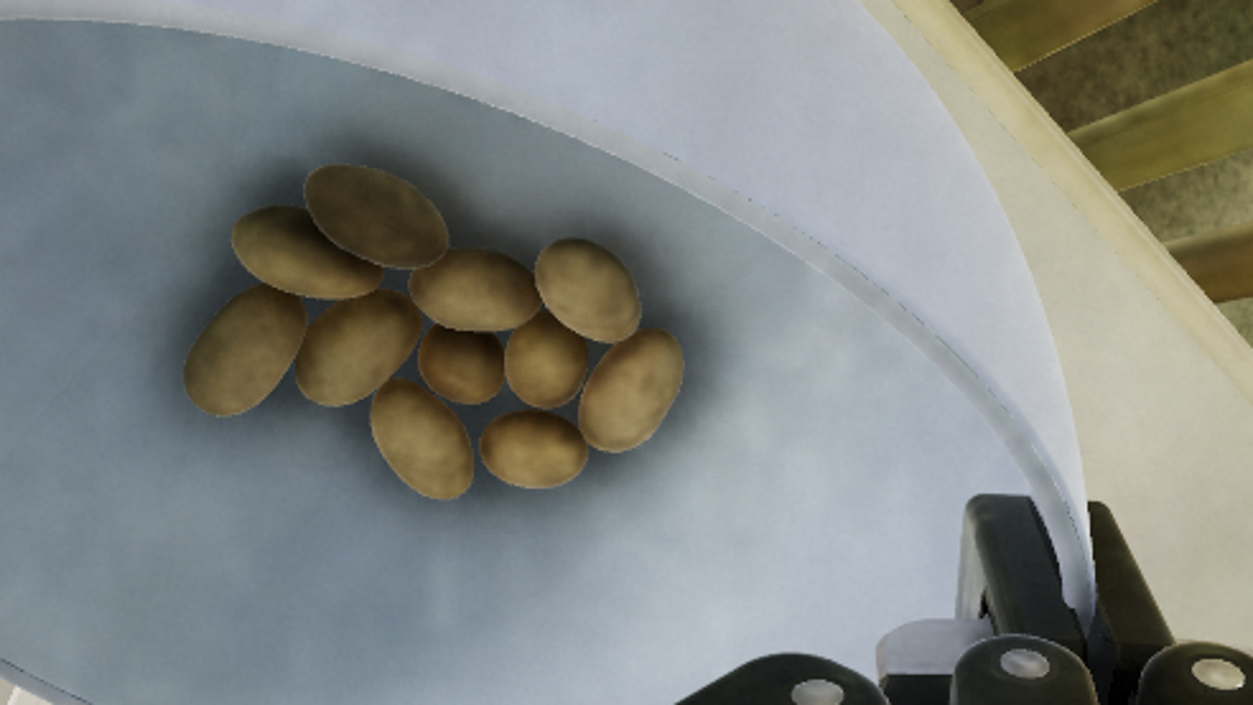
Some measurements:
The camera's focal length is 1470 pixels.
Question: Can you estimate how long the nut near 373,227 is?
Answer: 2.0 centimeters

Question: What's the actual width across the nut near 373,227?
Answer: 1.2 centimeters

